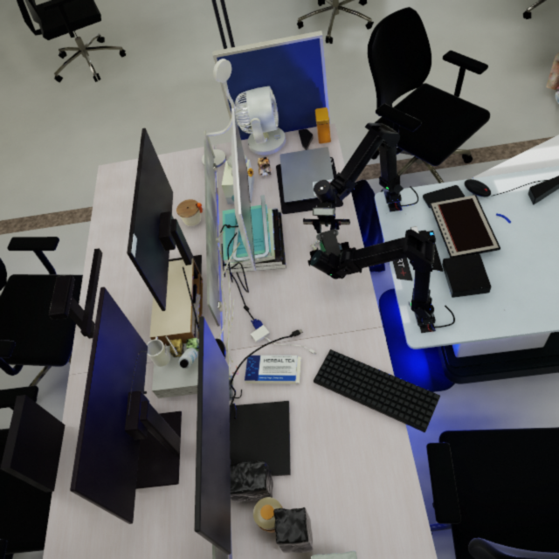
Prompt: Which is of larger size, the white printed box at column 262, row 366 or the black keyboard at column 341, row 380? Tell me briefly.
Response: The black keyboard, by longest dimension.

Prompt: How long is the white fan at its longest point? Round it. Tell me briefly.
Response: 1 ft, roughly.

Prompt: Pick the nearer of the white fan and the white printed box at column 262, row 366. Answer in a sentence.
Response: The white printed box is the nearer one.

Prompt: Does the white fan fit in 0.3 ft of space side to side? (yes/no)
Response: no

Prompt: Would the black keyboard at column 341, row 380 make it through a 0.57 ft-wide passage? (yes/no)
Response: yes

Prompt: narrower than 0.6 ft, the white printed box at column 262, row 366? (yes/no)
Response: yes

